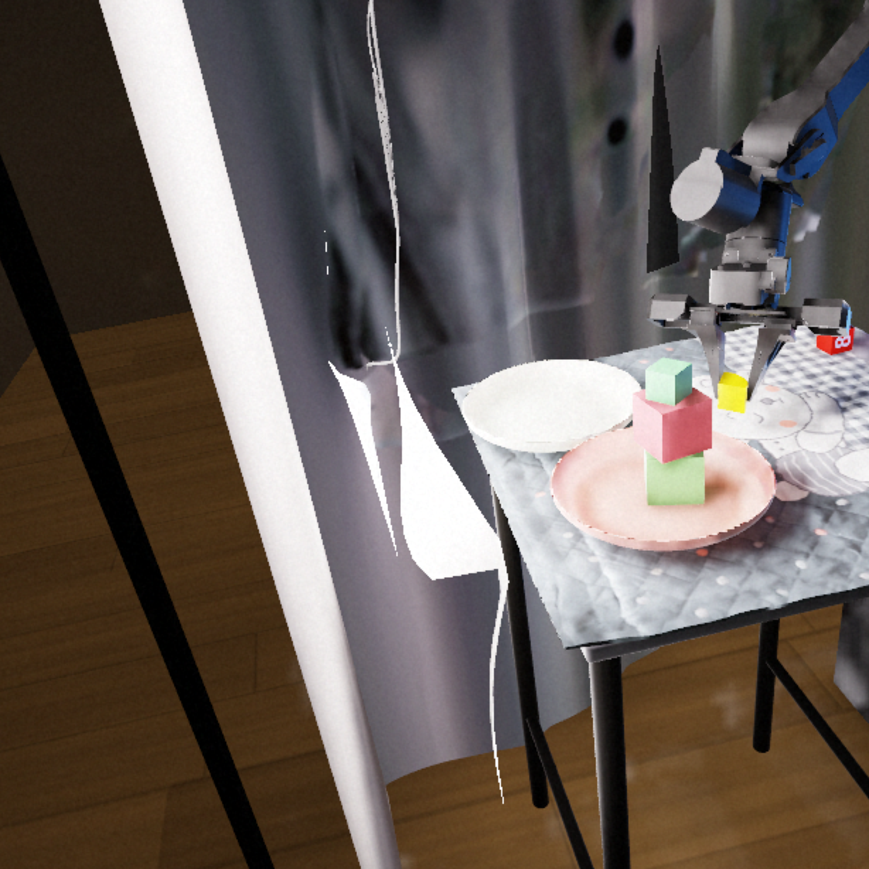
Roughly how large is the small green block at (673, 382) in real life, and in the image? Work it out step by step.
Real size ≈ 4.0 cm
Opposite edges: (645, 382), (692, 382)
Apparent size = 692 - 645 = 47 px
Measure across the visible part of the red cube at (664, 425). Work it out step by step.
Real size ≈ 6.8 cm
Opposite edges: (634, 427), (711, 423)
Apparent size = √((711 - 634)² + (427 - 423)²) = 77 px
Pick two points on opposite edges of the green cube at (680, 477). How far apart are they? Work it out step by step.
Real size ≈ 5.1 cm
Opposite edges: (645, 477), (704, 477)
Apparent size = 704 - 645 = 59 px
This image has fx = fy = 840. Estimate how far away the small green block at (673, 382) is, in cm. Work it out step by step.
Distance = focal length · real size / apparent size = 840 · 4.0 / 47 = 71.5 cm
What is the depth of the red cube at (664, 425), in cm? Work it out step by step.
Distance = focal length · real size / apparent size = 840 · 6.8 / 77 = 74.2 cm
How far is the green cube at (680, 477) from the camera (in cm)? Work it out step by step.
Distance = focal length · real size / apparent size = 840 · 5.1 / 59 = 72.6 cm
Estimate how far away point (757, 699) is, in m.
1.37
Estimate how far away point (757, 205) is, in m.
0.79
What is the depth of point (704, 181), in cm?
77.3
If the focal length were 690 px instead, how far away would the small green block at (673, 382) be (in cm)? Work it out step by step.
Distance = focal length · real size / apparent size = 690 · 4.0 / 47 = 58.7 cm
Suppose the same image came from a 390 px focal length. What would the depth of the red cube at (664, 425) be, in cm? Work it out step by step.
Distance = focal length · real size / apparent size = 390 · 6.8 / 77 = 34.4 cm
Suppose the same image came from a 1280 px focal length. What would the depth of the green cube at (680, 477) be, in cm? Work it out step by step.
Distance = focal length · real size / apparent size = 1280 · 5.1 / 59 = 110.6 cm
